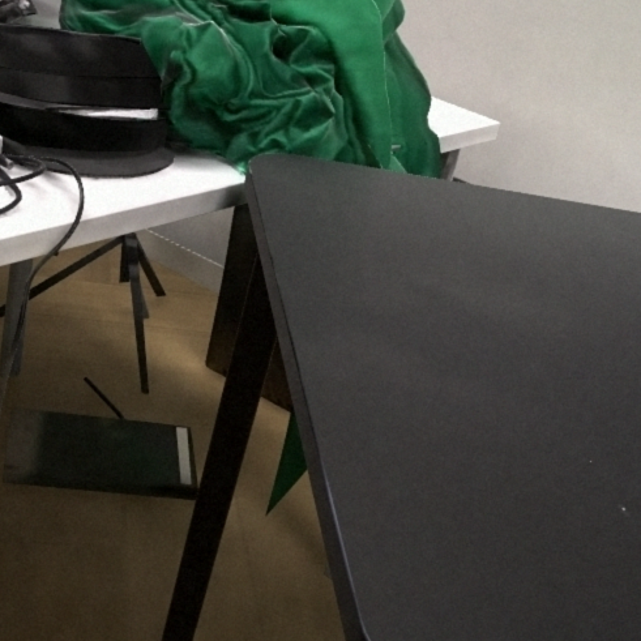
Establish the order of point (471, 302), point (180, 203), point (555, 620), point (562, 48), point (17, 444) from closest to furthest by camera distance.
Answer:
point (555, 620)
point (471, 302)
point (180, 203)
point (17, 444)
point (562, 48)

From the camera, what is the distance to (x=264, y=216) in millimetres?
902

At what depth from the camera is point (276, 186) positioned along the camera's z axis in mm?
973

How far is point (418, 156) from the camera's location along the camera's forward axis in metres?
1.28

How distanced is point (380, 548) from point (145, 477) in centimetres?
135.8

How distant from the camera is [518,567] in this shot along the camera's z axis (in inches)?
21.57

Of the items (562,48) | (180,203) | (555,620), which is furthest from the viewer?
(562,48)

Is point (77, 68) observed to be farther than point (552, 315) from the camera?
Yes

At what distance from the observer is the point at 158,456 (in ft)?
6.28

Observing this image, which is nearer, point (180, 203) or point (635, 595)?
point (635, 595)

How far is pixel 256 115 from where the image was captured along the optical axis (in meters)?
1.06

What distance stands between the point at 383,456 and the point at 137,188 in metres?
0.44

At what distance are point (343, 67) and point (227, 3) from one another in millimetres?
128

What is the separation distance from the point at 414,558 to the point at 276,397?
1645mm

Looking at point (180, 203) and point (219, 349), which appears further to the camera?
point (219, 349)

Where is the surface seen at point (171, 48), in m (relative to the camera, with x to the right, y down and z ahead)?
(-0.133, -0.243, 1.032)

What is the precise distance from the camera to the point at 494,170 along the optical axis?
2148mm

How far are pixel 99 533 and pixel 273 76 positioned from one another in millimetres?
895

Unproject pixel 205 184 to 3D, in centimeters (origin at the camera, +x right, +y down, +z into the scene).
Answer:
(-10.1, -11.9, 101.0)

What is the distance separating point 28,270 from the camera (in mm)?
1995

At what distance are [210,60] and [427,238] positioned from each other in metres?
0.26

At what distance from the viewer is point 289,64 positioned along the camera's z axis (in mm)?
1097

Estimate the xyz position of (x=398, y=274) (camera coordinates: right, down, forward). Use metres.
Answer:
(0.058, -0.034, 0.852)
